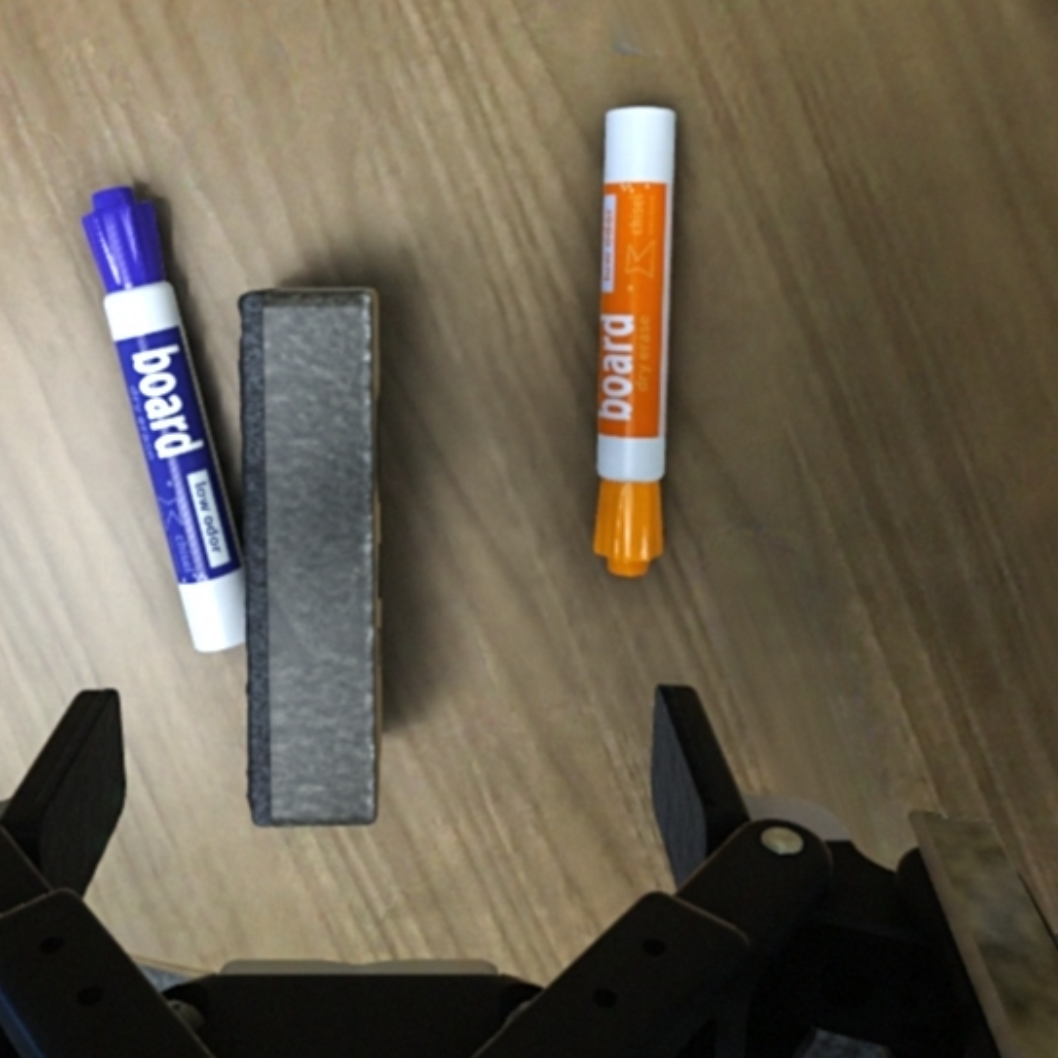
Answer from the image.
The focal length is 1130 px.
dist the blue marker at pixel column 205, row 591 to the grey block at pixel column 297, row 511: 5.1 cm
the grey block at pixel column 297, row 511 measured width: 3.1 cm
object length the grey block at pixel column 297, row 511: 12.4 cm
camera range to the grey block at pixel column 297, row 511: 25.5 cm
